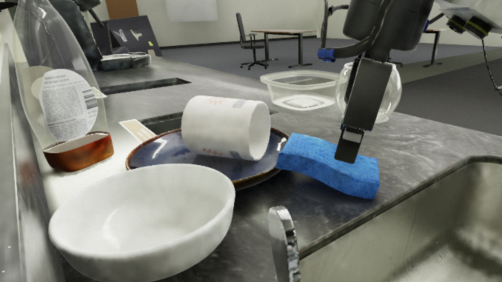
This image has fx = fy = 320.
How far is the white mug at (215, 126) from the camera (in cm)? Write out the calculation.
True span ≈ 12.3 cm
Opposite edges: (181, 123), (270, 132)
Apparent span = √((270 - 181)² + (132 - 123)²) = 89 px
Depth = focal length · true span / apparent span = 320 · 12.3 / 89 = 44.2 cm
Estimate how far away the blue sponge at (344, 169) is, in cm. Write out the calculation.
True span ≈ 11.2 cm
Opposite edges: (283, 148), (379, 182)
Apparent span = √((379 - 283)² + (182 - 148)²) = 102 px
Depth = focal length · true span / apparent span = 320 · 11.2 / 102 = 35.1 cm
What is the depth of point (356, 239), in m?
0.334
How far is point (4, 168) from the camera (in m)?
0.203
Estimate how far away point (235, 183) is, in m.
0.345
